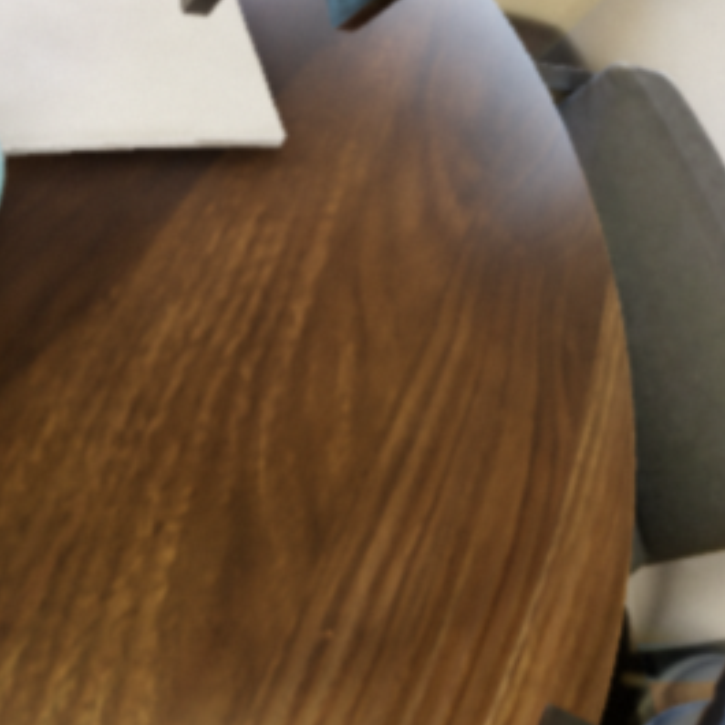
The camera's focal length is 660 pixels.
Which is closer: the point at (351,652), the point at (507,518)? Answer: The point at (351,652).
Give me the range from the camera to the point at (441,343). Answer: About 190mm.
Estimate depth: the point at (110,373). Answer: About 138mm.
please estimate depth for the point at (502,151) Answer: About 240mm.
What distance separates the point at (436,335) from the camera? Answer: About 190mm.
